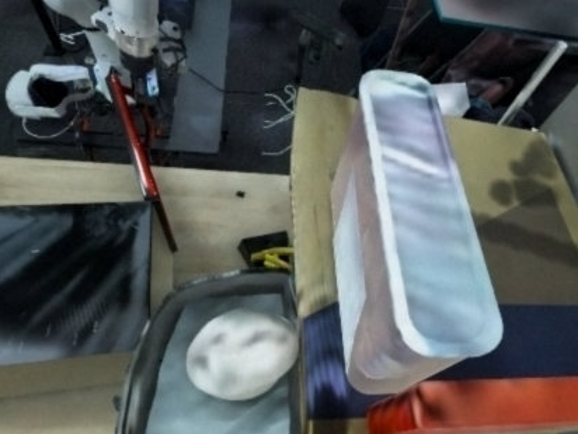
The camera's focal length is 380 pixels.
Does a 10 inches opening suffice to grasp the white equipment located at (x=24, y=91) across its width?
Yes
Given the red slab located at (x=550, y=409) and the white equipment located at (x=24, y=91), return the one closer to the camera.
The red slab
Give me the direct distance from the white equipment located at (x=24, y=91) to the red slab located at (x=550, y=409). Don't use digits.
Fifty-eight inches
